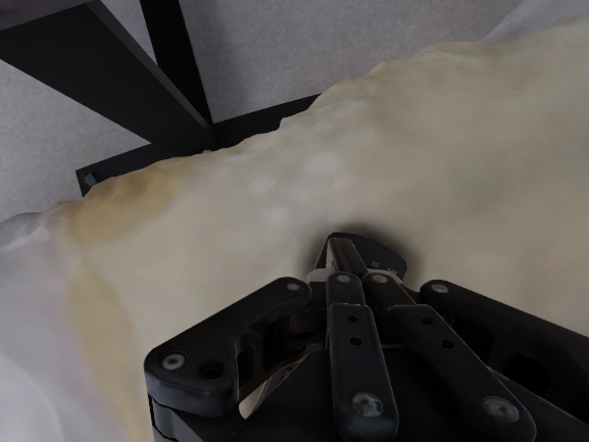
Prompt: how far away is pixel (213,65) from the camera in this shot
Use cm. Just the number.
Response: 88.4

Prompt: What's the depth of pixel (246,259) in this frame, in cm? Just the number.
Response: 20.2

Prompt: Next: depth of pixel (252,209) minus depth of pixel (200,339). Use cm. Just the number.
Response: 11.8

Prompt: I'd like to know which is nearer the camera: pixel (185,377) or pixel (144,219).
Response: pixel (185,377)

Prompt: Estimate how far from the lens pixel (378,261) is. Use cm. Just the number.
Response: 19.7

